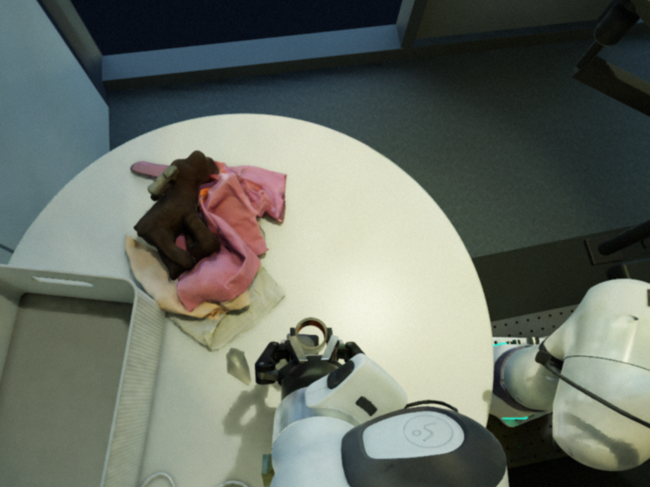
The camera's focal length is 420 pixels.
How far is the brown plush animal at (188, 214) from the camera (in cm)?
71.0
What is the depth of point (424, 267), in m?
0.772
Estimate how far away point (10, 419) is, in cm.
73.3
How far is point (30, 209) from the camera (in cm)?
134.1
